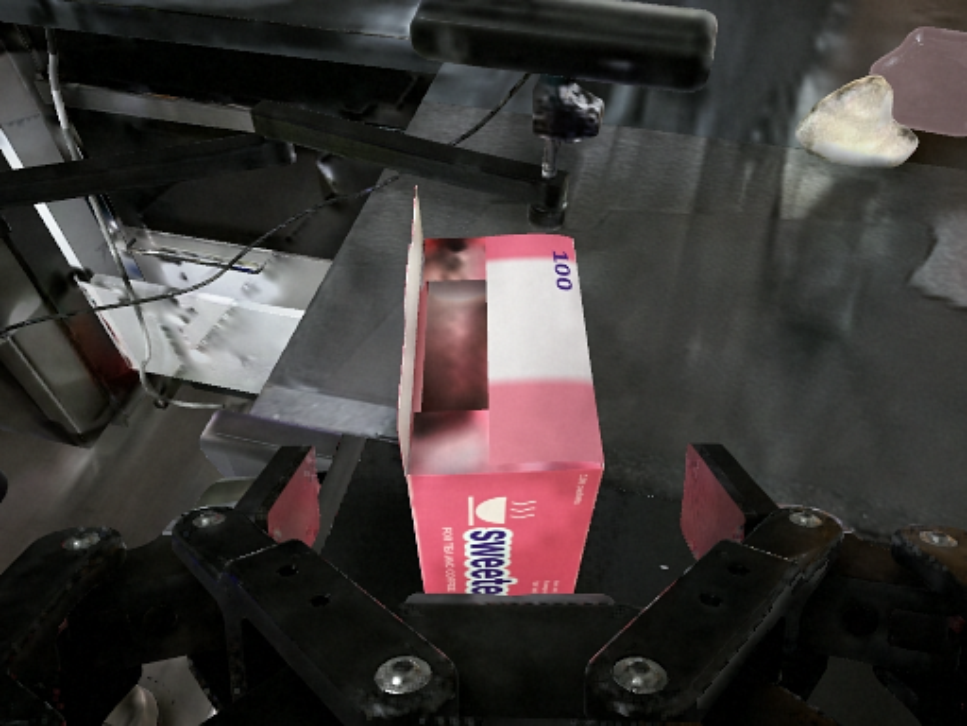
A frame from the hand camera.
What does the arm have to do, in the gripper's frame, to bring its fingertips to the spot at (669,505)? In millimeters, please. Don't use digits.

right by one hundred millimetres / down by one hundred seven millimetres / forward by one hundred ninety-eight millimetres

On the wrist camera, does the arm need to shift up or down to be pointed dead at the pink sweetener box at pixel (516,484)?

down

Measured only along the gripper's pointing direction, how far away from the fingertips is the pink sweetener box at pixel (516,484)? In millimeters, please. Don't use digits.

sixty millimetres

